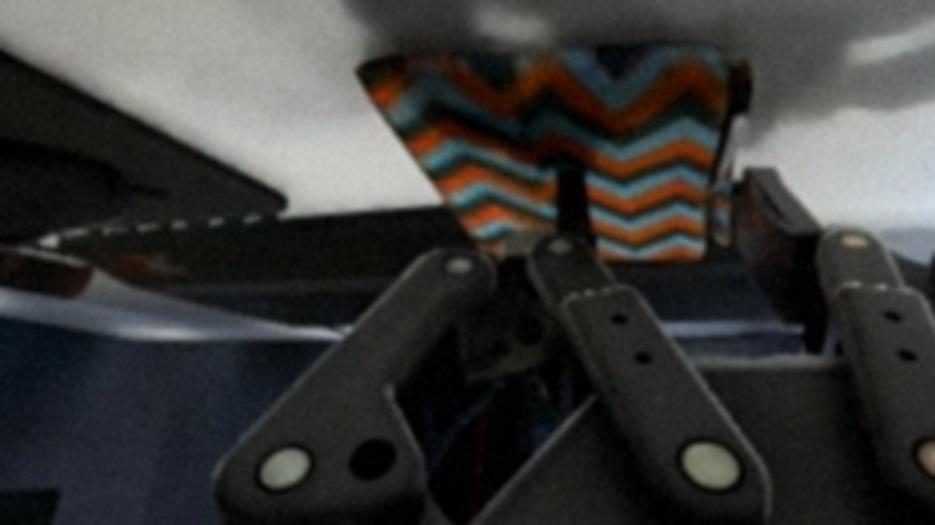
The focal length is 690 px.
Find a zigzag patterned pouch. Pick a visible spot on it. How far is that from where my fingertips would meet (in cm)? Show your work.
Where the fingertips would meet: pixel (659, 203), depth: about 17.3 cm
Zigzag patterned pouch: pixel (650, 139), depth: about 15.0 cm
Forward = object depth - fingertip depth = 15.0 - 17.3 = -2.3 cm
Right of the fingertips: about -0.6 cm
Down from the fingertips: about -1.5 cm
Total distance = sqrt(forward^2 + right^2 + down^2) = sqrt((-2.3)^2 + (-0.6)^2 + (-1.5)^2) = 2.8 cm
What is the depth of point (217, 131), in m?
0.197
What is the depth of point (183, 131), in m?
0.198
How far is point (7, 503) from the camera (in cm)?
47.6
